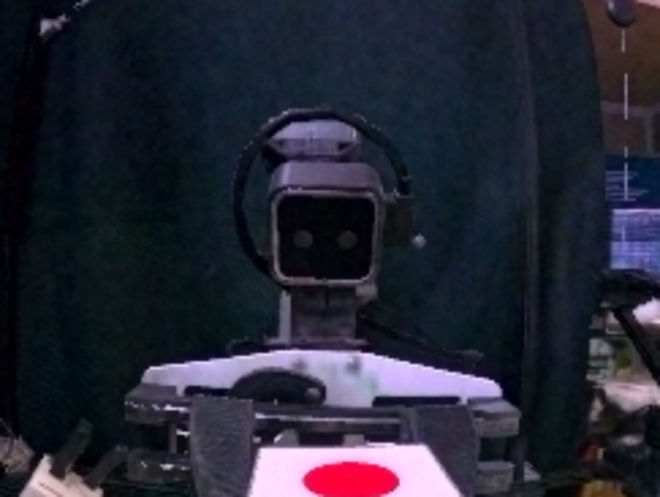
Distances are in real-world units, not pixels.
> What's the distance between the point at (156, 275) and the point at (479, 484)?
57.8 centimeters
> Compute the depth of the point at (156, 275) in camera coordinates.
67.7 centimeters
> Say how far the point at (232, 262) is from the point at (286, 234).
55.1 centimeters
> So how far is the point at (202, 430) from the point at (17, 256)?
66.7 centimeters
> Pick the farther one: the point at (232, 262) or the point at (479, 484).
the point at (232, 262)
> the point at (23, 438) or the point at (202, 430) nearer to camera
the point at (202, 430)
> In this picture, how far from the camera is the point at (17, 256)?
65.9 centimeters
> Need depth of the point at (286, 234) from the camera.
20.7 centimeters
